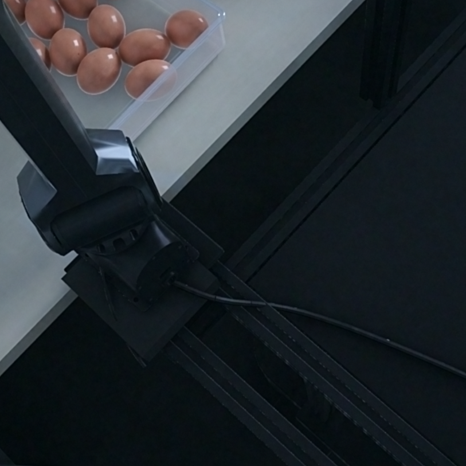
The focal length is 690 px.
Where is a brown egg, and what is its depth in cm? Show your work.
Position in the image: (138, 40)
Endpoints: (118, 52), (169, 40)
Apparent size = sqrt((169 - 118)^2 + (52 - 40)^2) = 52 px
Physical size: about 5.8 cm
Distance = focal length * physical size / apparent size = 690 * 5.8 / 52 = 77.0 cm
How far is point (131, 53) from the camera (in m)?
0.76
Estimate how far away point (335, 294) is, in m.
0.70
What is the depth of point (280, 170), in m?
1.57
